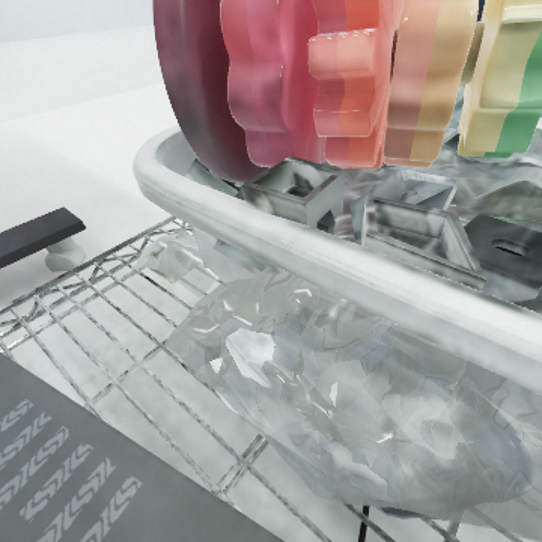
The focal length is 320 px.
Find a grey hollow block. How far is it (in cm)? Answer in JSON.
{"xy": [309, 182], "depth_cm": 16.1}
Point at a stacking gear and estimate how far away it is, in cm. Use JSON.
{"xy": [432, 70], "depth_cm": 14.5}
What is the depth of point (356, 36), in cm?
14.2
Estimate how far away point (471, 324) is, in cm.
9.3
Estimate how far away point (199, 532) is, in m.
0.078
